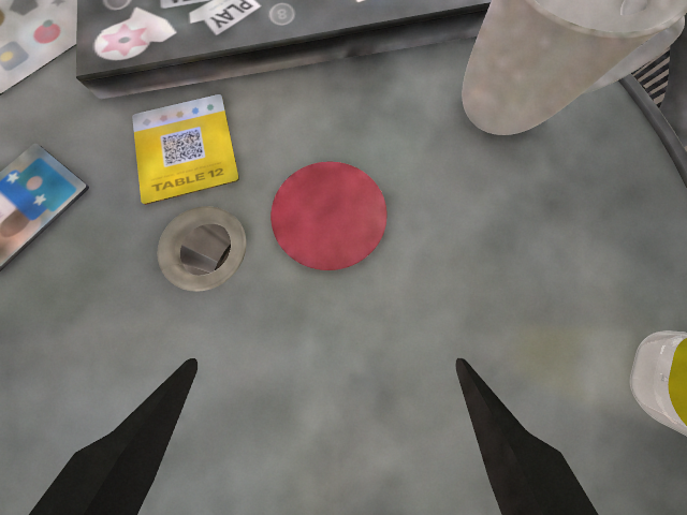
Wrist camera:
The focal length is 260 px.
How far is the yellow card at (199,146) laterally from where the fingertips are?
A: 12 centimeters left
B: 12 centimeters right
A
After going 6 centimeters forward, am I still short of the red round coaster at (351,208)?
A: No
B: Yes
B
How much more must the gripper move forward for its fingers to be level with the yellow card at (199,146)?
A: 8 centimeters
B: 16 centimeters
B
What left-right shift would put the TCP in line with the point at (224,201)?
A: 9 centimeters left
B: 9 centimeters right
A
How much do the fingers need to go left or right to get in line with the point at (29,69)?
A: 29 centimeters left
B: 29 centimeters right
A
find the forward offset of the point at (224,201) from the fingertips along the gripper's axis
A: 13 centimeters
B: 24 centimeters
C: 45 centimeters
A
